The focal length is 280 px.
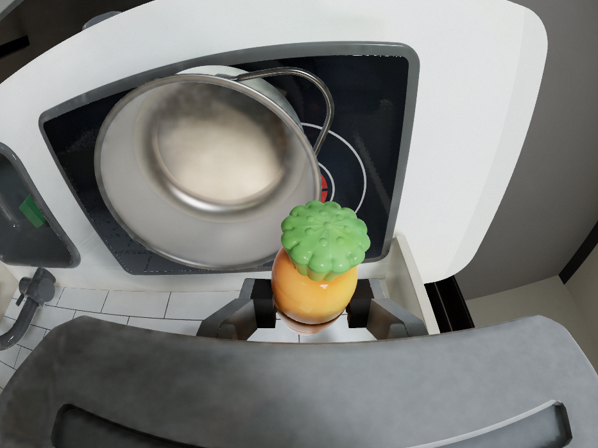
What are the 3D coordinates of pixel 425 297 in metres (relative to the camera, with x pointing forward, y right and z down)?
(0.190, 0.095, 0.056)

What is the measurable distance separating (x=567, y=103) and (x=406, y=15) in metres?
1.11

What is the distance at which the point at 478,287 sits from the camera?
1420 millimetres

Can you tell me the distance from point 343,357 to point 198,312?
0.24 metres

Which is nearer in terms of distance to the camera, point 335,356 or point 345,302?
point 335,356

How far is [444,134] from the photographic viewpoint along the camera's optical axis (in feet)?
0.56

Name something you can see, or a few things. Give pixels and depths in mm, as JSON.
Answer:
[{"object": "silver pot", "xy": [231, 152], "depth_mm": 172}, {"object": "tap spout", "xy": [30, 309], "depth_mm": 232}, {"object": "carrot", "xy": [324, 259], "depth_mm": 86}]

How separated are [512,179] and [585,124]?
466 millimetres

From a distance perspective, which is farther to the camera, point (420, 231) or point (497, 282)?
point (497, 282)

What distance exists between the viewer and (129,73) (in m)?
0.13

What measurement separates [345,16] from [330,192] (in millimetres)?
119

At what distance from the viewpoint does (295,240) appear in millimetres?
91

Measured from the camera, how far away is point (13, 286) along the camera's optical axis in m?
0.29

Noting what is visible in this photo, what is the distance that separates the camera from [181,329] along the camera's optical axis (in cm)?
25.9

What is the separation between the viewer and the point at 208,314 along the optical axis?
0.889 feet

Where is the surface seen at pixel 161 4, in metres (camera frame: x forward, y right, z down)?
(0.106, -0.077, -0.120)

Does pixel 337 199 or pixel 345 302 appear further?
pixel 337 199

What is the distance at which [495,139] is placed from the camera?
169mm
